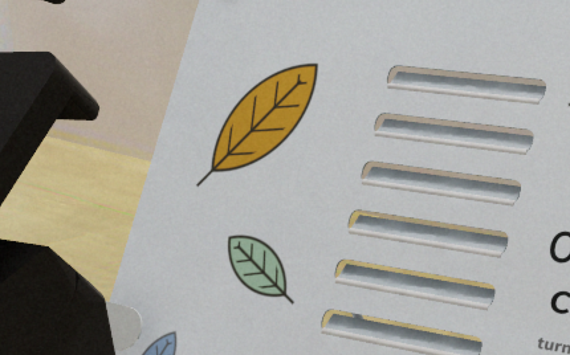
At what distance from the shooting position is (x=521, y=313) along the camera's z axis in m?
0.389

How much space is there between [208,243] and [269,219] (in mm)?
22

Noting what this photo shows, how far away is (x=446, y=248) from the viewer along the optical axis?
16.00 inches

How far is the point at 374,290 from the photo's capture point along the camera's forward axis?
0.414m

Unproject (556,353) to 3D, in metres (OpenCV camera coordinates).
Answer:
(0.073, 0.047, 0.380)

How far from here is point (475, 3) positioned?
42.8 centimetres

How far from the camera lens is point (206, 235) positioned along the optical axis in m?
0.450

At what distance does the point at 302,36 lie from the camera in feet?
1.495

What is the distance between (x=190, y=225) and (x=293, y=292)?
0.046 m

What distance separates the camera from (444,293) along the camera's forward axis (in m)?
0.404

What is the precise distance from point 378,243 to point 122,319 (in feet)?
0.257

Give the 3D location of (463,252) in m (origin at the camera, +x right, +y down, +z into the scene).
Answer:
(0.050, 0.021, 0.403)

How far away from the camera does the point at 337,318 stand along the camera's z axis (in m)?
0.420

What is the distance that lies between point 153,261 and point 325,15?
0.309 ft

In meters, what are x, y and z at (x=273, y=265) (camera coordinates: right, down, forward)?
(-0.003, 0.026, 0.434)

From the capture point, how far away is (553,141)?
0.401m

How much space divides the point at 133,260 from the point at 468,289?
0.115 meters
